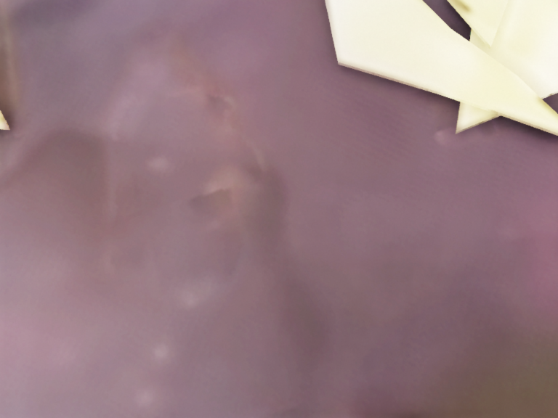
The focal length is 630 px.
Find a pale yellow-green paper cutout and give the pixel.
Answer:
(361,32)

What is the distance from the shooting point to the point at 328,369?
0.182 meters

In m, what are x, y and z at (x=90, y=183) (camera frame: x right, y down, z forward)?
(-0.062, -0.008, 0.207)

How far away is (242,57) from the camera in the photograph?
0.743 feet

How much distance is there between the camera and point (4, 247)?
19.8cm

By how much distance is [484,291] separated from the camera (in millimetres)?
190

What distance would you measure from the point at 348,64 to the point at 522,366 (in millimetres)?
113

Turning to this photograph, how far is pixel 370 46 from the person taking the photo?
224mm

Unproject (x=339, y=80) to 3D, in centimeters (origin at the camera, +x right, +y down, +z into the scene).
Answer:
(2.1, -4.5, 22.2)

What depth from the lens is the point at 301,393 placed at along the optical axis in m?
0.179

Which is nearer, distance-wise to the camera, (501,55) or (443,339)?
(443,339)

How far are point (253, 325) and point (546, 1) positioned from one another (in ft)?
0.523

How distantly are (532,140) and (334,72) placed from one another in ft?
0.233

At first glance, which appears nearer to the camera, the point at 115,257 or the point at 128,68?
the point at 115,257

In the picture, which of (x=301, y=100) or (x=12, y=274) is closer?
(x=12, y=274)

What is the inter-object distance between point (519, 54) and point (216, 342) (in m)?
0.144

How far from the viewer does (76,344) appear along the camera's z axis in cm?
18.6

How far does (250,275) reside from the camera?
0.193 m
